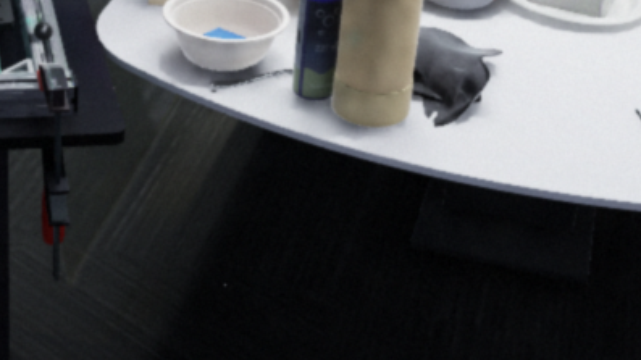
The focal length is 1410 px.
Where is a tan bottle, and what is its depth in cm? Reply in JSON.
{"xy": [378, 4], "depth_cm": 155.0}
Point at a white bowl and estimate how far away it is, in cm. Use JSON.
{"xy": [247, 8], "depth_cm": 178.5}
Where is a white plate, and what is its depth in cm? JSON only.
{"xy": [628, 5], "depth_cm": 200.0}
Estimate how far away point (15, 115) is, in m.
1.563
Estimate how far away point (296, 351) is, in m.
2.429
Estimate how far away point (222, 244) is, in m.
2.689
